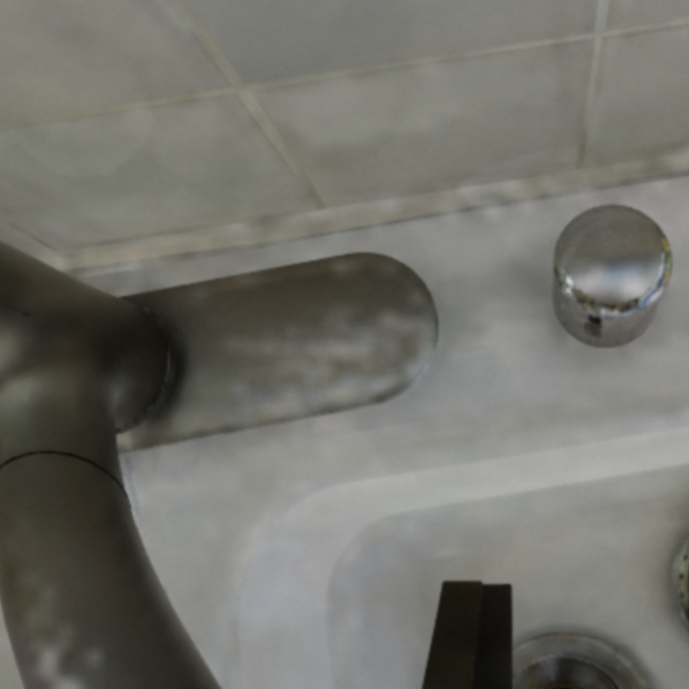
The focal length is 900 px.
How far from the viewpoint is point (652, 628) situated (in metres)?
0.523

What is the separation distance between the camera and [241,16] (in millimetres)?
238

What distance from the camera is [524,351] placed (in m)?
0.362

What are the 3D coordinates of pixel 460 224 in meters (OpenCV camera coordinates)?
(0.051, -0.052, 0.377)

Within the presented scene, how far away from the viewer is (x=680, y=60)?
0.277 m

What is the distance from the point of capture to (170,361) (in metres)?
0.373

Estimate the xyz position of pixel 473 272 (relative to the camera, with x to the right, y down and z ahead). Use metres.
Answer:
(0.055, -0.031, 0.372)

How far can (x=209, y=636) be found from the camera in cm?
39.8

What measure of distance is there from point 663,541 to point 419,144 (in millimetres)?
320

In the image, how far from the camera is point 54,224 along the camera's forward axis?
36.9cm

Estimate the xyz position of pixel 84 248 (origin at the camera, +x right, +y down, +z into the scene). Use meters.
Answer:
(-0.103, -0.042, 0.399)

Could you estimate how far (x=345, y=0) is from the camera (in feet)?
0.763

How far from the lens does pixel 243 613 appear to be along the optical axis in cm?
41.3
